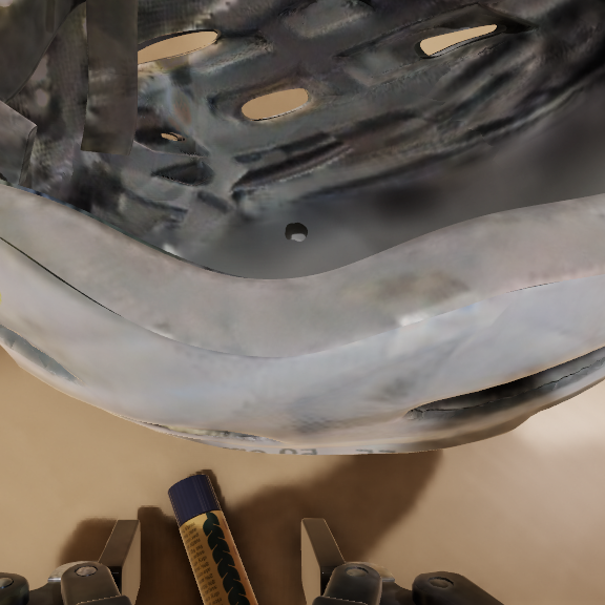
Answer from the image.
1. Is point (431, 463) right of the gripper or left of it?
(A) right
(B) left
A
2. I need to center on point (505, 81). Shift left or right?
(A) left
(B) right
B
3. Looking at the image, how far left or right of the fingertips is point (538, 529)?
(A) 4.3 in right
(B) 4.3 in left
A
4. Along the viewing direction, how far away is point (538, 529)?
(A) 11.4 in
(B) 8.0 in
B
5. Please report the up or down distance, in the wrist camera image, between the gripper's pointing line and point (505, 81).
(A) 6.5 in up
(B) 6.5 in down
A
